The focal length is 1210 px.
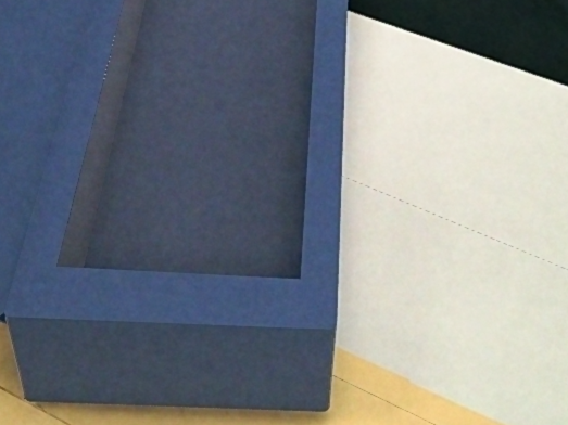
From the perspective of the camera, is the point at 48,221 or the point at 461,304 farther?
the point at 461,304

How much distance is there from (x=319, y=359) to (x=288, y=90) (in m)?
0.080

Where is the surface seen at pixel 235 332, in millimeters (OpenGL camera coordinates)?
(-8, -19, -193)

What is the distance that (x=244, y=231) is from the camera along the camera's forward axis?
0.231 meters

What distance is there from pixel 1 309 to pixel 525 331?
0.312 feet

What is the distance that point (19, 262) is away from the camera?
0.658ft

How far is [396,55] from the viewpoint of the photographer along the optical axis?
278mm

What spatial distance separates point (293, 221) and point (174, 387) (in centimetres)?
4.4

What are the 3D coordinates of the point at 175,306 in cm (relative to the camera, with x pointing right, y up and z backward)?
(-1.7, -1.5, -19.5)

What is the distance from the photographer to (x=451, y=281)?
0.233 meters

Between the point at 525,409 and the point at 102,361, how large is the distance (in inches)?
2.90

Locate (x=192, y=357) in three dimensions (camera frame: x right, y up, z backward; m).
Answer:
(-0.015, -0.024, -0.198)

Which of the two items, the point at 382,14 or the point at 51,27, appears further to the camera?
the point at 382,14

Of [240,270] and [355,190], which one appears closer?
[240,270]

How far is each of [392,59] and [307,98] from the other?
0.098ft

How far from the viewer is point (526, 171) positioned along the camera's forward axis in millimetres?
253

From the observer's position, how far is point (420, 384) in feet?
0.708

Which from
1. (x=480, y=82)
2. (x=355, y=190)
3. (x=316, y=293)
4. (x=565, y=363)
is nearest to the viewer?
(x=316, y=293)

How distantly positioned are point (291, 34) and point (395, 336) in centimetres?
8.3

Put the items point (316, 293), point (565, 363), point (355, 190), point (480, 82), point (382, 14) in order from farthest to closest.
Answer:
point (382, 14) > point (480, 82) > point (355, 190) > point (565, 363) > point (316, 293)

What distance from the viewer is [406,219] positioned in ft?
0.797

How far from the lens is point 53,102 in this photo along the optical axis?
0.227 m

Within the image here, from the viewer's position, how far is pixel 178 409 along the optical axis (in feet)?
0.696
